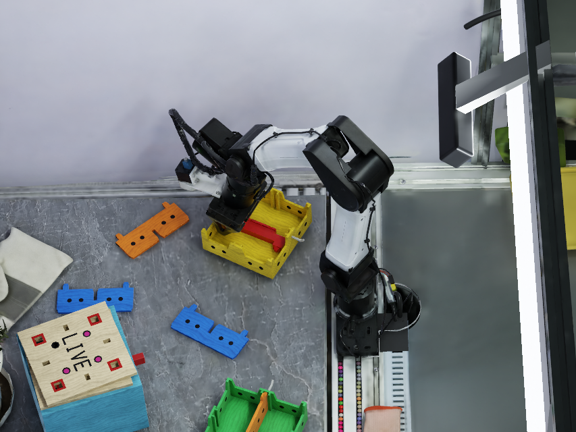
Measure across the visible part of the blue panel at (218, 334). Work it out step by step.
True span ~ 13.1 cm
Opposite edges: (178, 314), (243, 347)
Span in the image = sqrt((243 - 178)**2 + (347 - 314)**2) = 73 px
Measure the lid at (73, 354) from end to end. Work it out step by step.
True span ~ 15.2 cm
Opposite edges: (32, 370), (121, 337)
Span in the image = sqrt((121 - 32)**2 + (370 - 337)**2) = 95 px
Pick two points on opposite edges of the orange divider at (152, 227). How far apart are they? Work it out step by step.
True span ~ 13.0 cm
Opposite edges: (121, 249), (180, 209)
Span in the image = sqrt((180 - 121)**2 + (249 - 209)**2) = 71 px
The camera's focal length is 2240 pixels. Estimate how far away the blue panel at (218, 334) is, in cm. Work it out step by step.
Depth = focal length * true span / span in the image = 2240 * 13.1 / 73 = 402.0 cm
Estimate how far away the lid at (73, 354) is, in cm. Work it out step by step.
Depth = focal length * true span / span in the image = 2240 * 15.2 / 95 = 358.4 cm
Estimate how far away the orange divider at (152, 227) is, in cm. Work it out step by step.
Depth = focal length * true span / span in the image = 2240 * 13.0 / 71 = 410.1 cm
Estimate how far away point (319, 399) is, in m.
3.726
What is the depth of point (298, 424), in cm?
364.8
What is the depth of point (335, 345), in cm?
379.7
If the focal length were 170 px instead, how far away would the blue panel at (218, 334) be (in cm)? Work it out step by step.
Depth = focal length * true span / span in the image = 170 * 13.1 / 73 = 30.5 cm
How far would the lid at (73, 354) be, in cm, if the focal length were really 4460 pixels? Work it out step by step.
Depth = focal length * true span / span in the image = 4460 * 15.2 / 95 = 713.6 cm
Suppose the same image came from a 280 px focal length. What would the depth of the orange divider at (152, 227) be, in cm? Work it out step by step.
Depth = focal length * true span / span in the image = 280 * 13.0 / 71 = 51.3 cm
